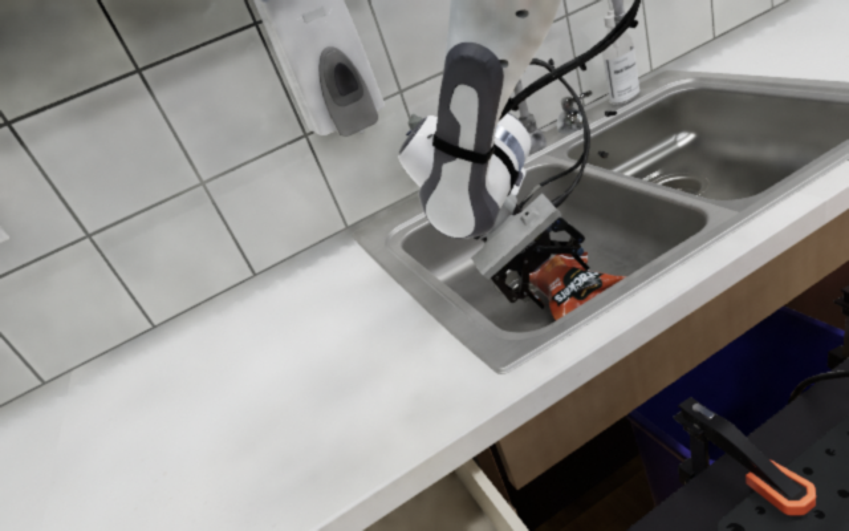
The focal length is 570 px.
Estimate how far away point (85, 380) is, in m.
0.97
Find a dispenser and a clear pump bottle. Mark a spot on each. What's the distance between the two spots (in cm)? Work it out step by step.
Dispenser: at (353, 90), depth ≈ 95.0 cm
Clear pump bottle: at (618, 59), depth ≈ 117.3 cm
Gap across the image ≈ 53.5 cm
Depth gap = 117.3 - 95.0 = 22.3 cm
Total distance = √(gap across the image² + depth gap²) = √(53.5² + 22.3²) = 58.0 cm
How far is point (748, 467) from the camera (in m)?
0.43
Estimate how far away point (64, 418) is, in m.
0.89
